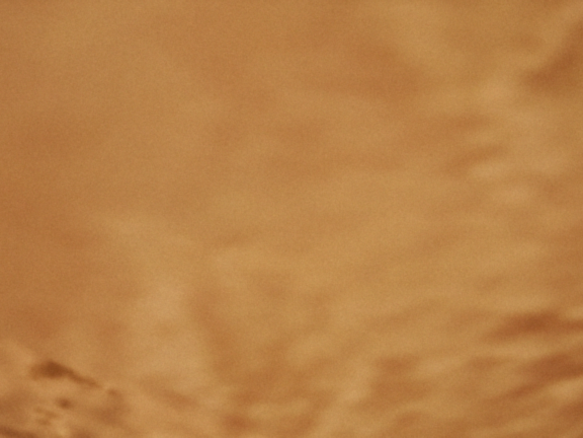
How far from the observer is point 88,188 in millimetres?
215

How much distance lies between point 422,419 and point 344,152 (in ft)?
0.35

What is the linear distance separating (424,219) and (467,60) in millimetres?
49

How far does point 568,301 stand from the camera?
23.6cm

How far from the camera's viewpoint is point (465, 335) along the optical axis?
0.24 metres

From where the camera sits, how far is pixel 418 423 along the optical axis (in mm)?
263

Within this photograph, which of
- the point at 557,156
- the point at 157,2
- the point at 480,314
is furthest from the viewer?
the point at 480,314

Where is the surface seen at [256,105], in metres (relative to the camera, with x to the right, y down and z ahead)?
(-0.009, -0.031, 0.203)

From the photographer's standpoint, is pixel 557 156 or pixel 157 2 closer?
pixel 157 2

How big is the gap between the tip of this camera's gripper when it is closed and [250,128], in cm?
12.6

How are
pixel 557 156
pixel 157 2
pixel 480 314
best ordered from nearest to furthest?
pixel 157 2, pixel 557 156, pixel 480 314

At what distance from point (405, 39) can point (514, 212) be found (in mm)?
63

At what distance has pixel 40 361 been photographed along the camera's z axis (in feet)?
0.82

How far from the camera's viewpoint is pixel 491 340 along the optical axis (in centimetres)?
24.4

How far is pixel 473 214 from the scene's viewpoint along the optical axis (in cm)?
22.0

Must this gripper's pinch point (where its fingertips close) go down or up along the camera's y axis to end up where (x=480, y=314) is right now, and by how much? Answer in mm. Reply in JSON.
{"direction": "down", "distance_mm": 42}

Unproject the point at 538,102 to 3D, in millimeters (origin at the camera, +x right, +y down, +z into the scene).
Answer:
(66, -31, 203)

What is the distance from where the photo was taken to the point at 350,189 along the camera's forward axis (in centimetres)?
21.6

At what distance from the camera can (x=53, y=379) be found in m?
0.25

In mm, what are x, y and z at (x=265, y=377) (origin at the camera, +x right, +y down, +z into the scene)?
(-9, 53, 252)

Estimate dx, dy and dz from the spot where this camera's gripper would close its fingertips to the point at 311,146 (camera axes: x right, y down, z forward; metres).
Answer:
(0.009, -0.009, 0.128)

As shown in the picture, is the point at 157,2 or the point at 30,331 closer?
the point at 157,2

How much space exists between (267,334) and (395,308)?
4.2cm

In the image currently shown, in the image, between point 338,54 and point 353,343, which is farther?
point 353,343

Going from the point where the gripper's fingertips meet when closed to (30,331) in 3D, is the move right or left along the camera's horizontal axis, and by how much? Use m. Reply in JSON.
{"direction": "left", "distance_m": 0.082}

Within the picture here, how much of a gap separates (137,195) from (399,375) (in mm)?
106

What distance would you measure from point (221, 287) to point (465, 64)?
0.323ft
